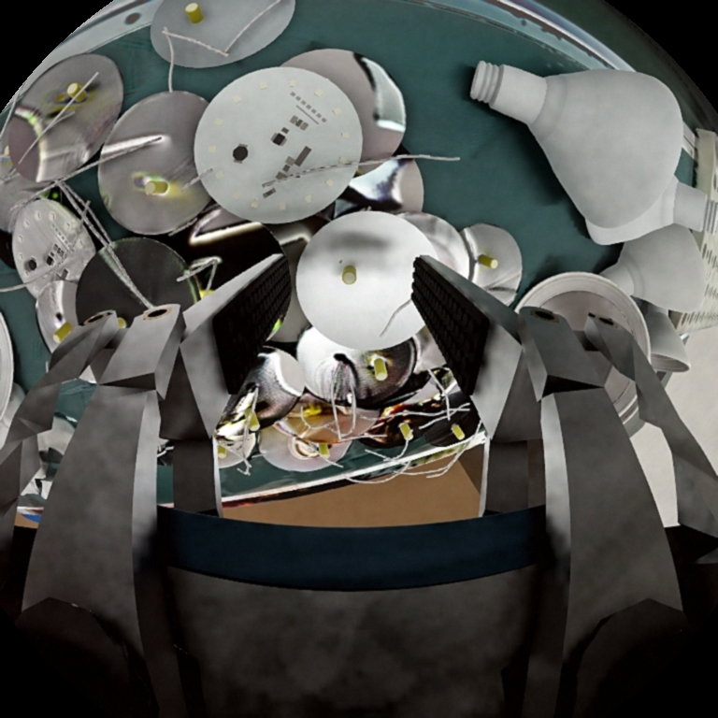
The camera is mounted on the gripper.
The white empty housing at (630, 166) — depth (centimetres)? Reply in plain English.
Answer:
About 8.1 cm.
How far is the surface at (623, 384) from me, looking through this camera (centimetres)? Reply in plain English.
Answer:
Roughly 16.0 cm.
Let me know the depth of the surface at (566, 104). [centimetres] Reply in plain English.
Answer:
Close to 8.7 cm.
